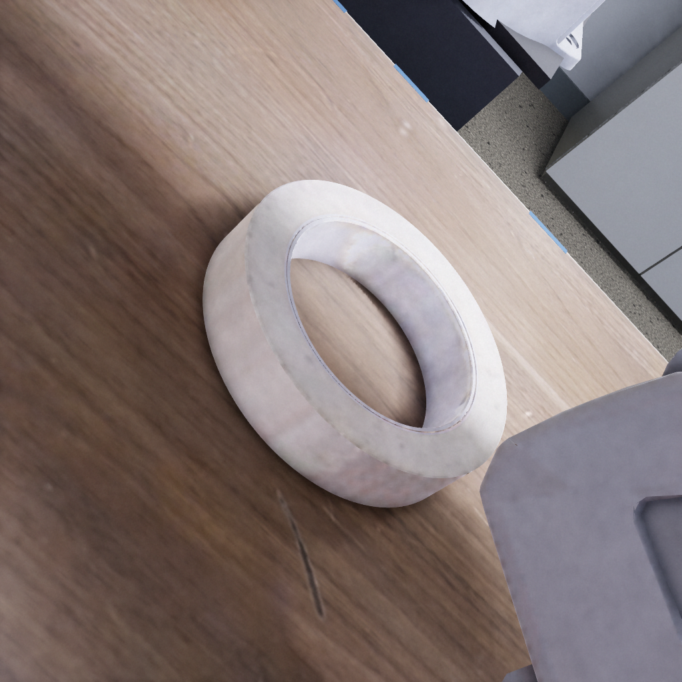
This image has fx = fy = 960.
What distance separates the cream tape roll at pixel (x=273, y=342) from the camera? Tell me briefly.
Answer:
It's about 277 millimeters away.
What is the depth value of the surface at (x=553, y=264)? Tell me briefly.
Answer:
477 millimeters from the camera.
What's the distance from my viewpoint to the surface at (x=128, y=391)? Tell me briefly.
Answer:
About 266 millimeters.
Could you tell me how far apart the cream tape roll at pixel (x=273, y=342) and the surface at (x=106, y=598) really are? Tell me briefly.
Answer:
Approximately 85 millimeters.
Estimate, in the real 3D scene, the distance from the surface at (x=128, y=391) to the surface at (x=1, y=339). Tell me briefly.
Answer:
They're about 37 millimeters apart.
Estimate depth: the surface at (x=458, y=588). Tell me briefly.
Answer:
312 millimeters or so.
